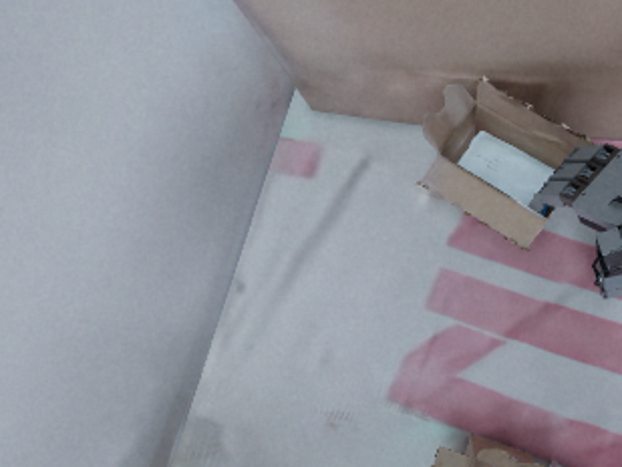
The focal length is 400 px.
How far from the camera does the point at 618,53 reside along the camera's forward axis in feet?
1.50

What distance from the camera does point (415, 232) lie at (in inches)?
29.90

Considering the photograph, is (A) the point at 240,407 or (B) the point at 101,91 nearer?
(B) the point at 101,91

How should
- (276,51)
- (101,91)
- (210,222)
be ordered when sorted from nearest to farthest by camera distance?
(101,91) → (276,51) → (210,222)

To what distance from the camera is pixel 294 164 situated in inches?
35.18

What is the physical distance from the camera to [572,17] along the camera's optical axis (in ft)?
1.41

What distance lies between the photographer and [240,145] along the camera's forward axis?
0.82m

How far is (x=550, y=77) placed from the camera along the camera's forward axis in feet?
1.77

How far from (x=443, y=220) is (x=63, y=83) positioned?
1.869ft

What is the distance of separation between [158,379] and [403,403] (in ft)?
1.40

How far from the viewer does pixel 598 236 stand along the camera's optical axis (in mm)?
367

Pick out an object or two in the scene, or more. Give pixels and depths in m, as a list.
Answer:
- open carton [542, 137]: 0.569 m

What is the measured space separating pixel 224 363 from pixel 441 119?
0.62 metres

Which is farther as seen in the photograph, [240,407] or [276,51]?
[240,407]

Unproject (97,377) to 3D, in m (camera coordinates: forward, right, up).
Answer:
(0.648, -0.272, -0.211)

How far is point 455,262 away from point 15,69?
0.63 metres

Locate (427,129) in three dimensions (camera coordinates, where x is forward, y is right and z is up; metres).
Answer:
(0.623, 0.202, 0.161)

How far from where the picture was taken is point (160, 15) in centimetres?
61.9
